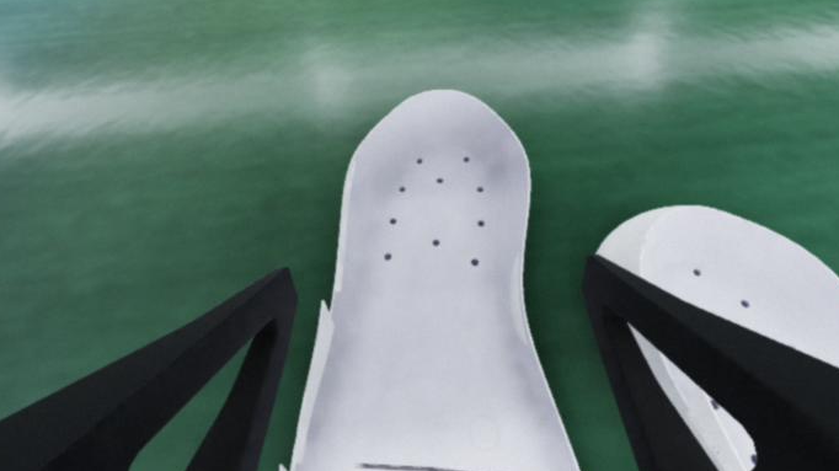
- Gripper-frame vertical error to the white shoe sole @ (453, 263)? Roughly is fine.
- Down 1 inch.
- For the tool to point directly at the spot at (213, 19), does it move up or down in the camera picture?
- Up.
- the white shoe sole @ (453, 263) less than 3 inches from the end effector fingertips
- Yes.
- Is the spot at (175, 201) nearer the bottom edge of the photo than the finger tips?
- No.
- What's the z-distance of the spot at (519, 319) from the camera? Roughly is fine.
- 6 inches.
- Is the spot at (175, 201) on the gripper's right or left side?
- Left.
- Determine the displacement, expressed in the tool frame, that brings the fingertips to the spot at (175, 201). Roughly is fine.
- Shift 5 inches left, 1 inch down and 3 inches forward.
